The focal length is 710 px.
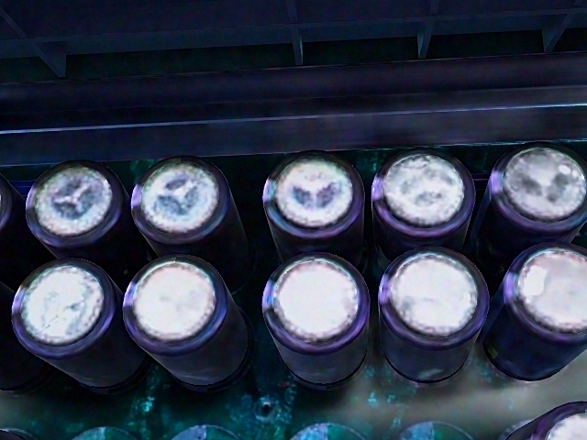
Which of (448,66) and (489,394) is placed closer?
(489,394)

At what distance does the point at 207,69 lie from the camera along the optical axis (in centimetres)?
32.3

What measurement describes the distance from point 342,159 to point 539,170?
0.067 m

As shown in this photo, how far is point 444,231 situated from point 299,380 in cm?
9.0

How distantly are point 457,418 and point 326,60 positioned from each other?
0.163 m

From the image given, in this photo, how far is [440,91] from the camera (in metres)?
0.326

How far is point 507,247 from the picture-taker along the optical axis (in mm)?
253

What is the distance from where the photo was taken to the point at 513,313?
223 millimetres

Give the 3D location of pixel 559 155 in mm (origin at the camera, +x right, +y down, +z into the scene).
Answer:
(91, -22, 241)

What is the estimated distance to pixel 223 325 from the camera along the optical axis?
23.1 centimetres

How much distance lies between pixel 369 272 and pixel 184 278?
0.299ft

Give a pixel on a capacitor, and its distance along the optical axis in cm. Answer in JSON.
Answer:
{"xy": [201, 313], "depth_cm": 23.0}

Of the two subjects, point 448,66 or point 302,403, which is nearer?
point 302,403

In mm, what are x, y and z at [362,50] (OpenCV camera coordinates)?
(31, -77, 319)

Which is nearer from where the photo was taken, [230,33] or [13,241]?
[13,241]

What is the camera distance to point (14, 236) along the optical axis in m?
0.256

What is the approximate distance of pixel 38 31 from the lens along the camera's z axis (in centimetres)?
28.8

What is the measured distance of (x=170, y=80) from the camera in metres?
0.313
